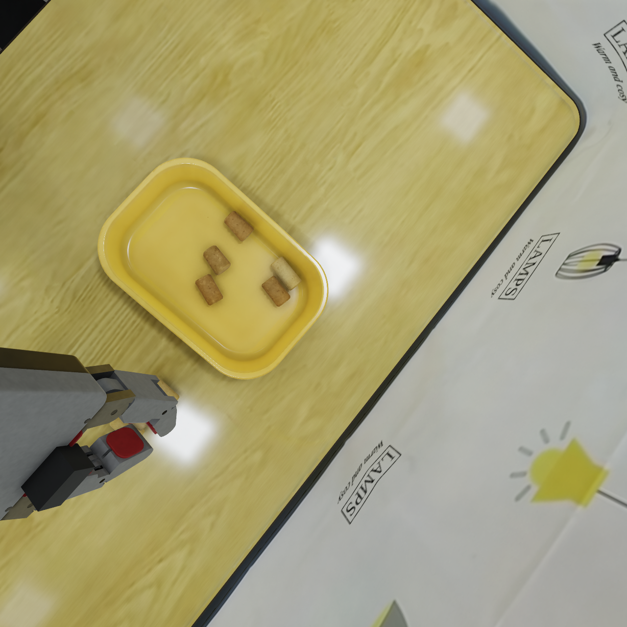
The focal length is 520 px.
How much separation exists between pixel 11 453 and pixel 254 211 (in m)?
0.349

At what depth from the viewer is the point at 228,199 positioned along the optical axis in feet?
2.029

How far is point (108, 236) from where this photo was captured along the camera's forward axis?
1.844 feet

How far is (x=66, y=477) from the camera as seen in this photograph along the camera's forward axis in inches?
14.21

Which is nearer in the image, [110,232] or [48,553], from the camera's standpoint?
[110,232]

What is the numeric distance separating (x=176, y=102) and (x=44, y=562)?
1.872 ft

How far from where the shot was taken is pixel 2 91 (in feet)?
1.948

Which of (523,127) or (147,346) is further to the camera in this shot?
(523,127)

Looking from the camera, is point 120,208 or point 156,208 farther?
point 156,208

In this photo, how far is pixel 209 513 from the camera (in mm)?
642

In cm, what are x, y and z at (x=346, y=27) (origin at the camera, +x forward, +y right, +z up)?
(66.0, 4.2, 36.6)

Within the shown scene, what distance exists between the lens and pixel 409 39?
26.57 inches

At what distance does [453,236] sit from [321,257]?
183 mm

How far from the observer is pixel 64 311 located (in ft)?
1.998

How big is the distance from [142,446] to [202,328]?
0.563ft

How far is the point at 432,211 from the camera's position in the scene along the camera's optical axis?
68.4cm

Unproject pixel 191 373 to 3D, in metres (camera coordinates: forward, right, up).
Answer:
(0.635, -0.150, -0.074)
